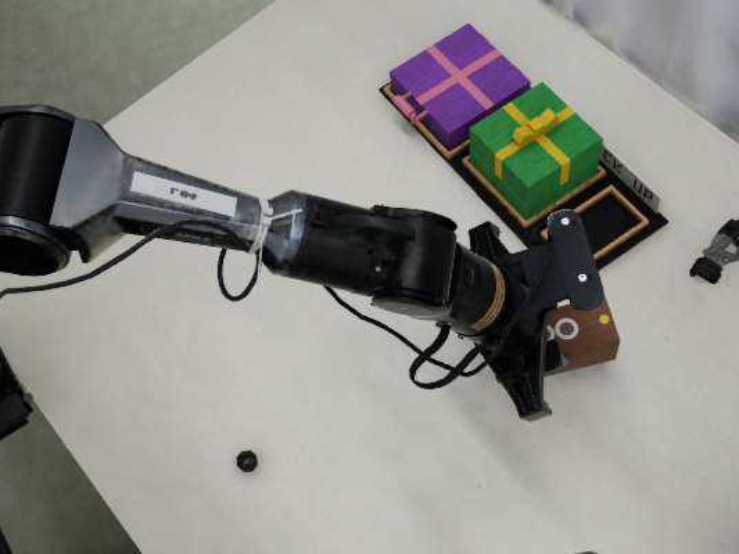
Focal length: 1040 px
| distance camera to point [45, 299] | 1040 mm |
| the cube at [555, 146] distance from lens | 985 mm |
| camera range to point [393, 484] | 910 mm |
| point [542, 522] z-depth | 881 mm |
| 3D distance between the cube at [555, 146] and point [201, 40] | 1380 mm |
